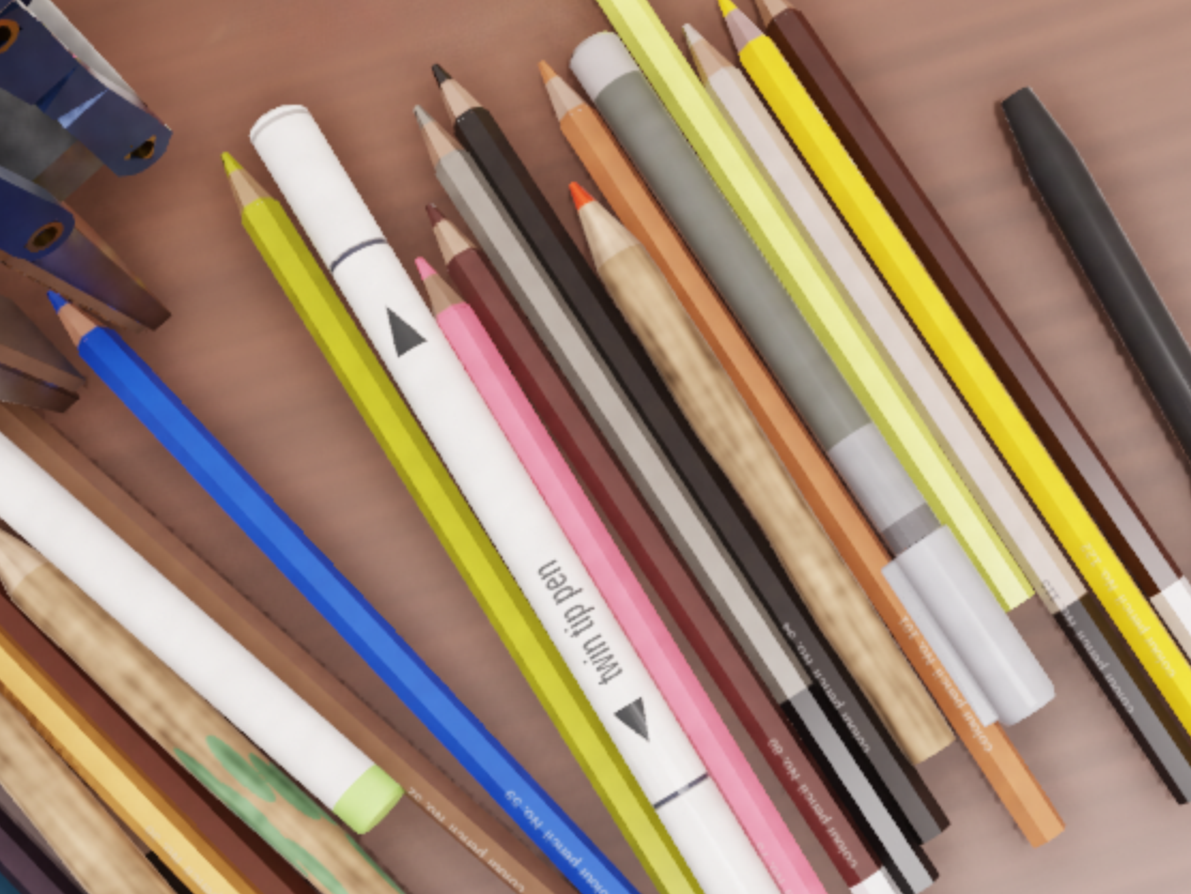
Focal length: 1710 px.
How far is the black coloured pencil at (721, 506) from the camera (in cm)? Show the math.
Real size ≈ 16.4 cm
Edge pixels: (433, 64), (937, 836)
Size in pixels = sqrt((937 - 433)^2 + (836 - 64)^2) = 922 px
Depth = focal length * real size / size in pixels = 1710 * 16.4 / 922 = 30.4 cm
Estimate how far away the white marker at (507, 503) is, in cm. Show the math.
Real size ≈ 11.1 cm
Edge pixels: (353, 248), (682, 793)
Size in pixels = sqrt((682 - 353)^2 + (793 - 248)^2) = 637 px
Depth = focal length * real size / size in pixels = 1710 * 11.1 / 637 = 29.8 cm
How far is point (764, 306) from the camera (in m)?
0.300
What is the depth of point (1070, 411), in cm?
30.7
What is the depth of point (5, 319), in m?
0.286
